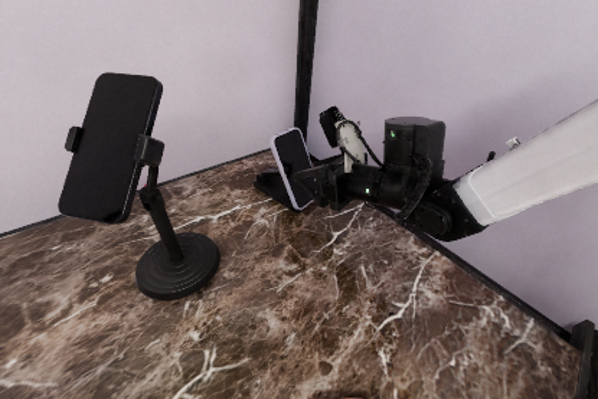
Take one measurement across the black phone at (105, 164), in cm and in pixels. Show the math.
True size ≈ 14.7 cm
Opposite edges: (91, 220), (130, 73)
Size in the image = sqrt((130 - 91)^2 + (220 - 73)^2) = 152 px
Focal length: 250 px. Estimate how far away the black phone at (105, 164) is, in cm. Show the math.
Depth = focal length * true size / size in the image = 250 * 14.7 / 152 = 24.2 cm
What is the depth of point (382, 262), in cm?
44.1
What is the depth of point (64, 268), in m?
0.359
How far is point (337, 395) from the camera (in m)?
0.290
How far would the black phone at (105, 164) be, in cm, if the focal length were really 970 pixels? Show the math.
Depth = focal length * true size / size in the image = 970 * 14.7 / 152 = 93.8 cm
